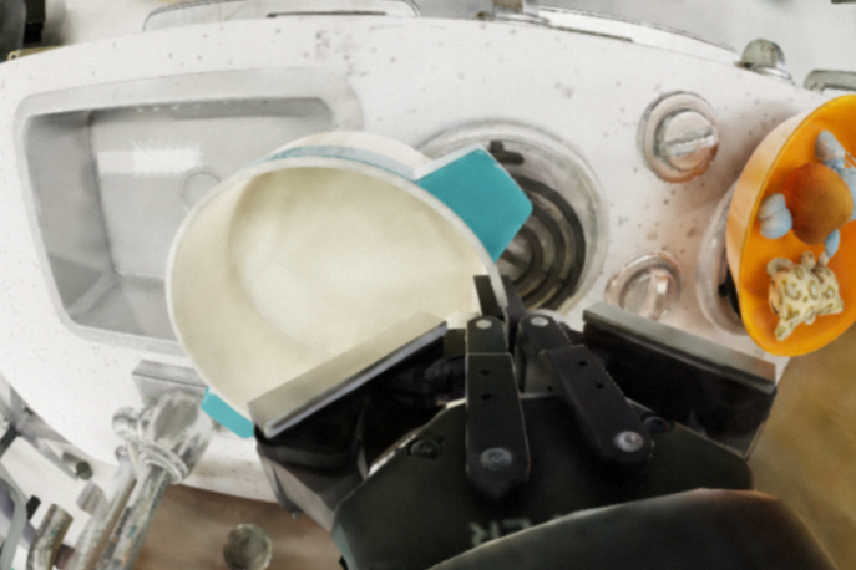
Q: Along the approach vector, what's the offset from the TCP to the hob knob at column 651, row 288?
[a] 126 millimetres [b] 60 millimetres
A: b
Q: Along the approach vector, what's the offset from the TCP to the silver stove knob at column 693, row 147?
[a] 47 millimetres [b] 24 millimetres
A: a
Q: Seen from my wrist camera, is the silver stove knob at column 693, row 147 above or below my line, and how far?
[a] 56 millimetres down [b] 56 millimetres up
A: b
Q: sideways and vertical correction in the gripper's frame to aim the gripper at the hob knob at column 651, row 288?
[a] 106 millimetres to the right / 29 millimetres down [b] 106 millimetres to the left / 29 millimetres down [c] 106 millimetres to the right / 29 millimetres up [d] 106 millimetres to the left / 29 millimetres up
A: a
